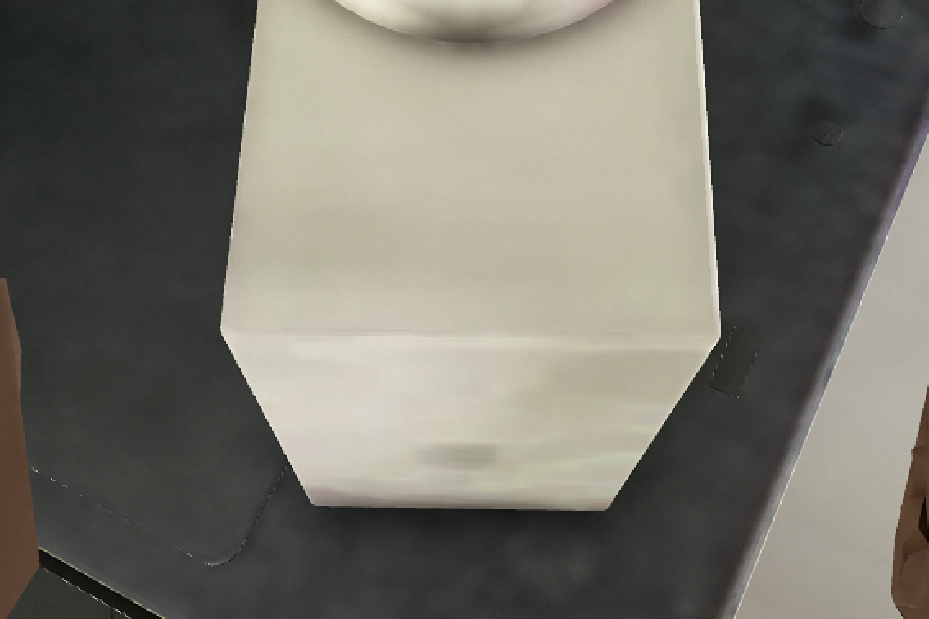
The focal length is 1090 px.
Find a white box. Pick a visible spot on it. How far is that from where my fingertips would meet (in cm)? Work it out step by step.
Where the fingertips would meet: pixel (461, 435), depth ≈ 8.3 cm
White box: pixel (508, 264), depth ≈ 10.4 cm
Ahead = object depth − fingertip depth = 10.4 − 8.3 = 2.1 cm
Right of the fingertips ≈ 0.5 cm
Down from the fingertips ≈ -1.4 cm
Distance = √(ahead² + right² + down²) = √(2.1² + 0.5² + (-1.4)²) = 2.6 cm
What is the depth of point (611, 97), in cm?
11.0
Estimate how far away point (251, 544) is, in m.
0.171
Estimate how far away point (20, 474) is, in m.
0.082
